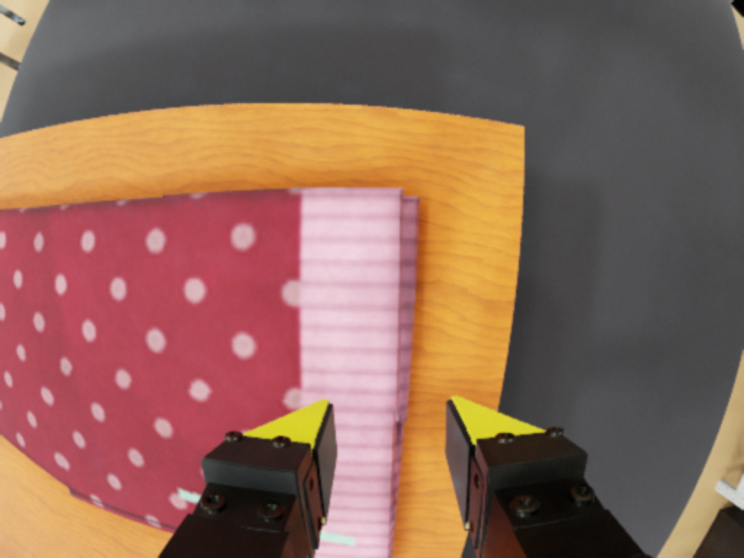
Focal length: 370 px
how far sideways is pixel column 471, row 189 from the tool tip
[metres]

Right: 0.028 m.

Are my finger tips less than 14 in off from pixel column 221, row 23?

Yes.

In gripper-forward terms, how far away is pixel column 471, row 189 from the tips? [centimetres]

2.3 cm.

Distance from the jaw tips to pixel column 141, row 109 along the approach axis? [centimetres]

10.0 cm.

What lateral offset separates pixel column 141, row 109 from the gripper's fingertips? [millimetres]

Left: 163 mm.

